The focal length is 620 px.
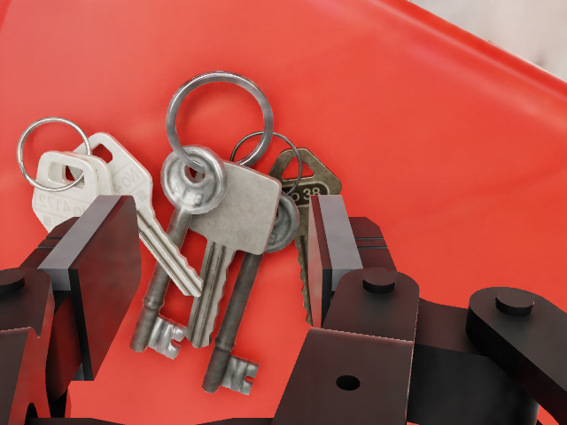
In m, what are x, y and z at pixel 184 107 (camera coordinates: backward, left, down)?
(-0.162, 0.026, -0.028)

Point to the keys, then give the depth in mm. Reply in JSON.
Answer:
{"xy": [236, 204], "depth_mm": 164}

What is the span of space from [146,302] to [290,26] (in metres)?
0.09

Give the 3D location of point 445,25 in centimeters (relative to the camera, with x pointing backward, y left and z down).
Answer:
(-15.8, -4.1, -4.8)

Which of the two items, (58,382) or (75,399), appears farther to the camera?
(75,399)

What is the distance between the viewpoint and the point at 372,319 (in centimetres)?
8.3

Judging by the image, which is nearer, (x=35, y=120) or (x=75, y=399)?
(x=35, y=120)

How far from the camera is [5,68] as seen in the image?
159 mm

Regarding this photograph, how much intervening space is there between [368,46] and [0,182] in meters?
0.11

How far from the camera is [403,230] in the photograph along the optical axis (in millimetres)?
173

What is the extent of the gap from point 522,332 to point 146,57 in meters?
0.12

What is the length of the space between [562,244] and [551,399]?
11.4 cm

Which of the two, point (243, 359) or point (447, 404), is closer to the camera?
point (447, 404)

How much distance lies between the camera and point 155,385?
189mm

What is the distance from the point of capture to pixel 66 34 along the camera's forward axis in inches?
6.15

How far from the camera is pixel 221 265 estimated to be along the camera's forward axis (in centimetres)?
17.1

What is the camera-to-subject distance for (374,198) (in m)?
0.17

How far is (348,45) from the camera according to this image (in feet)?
0.52
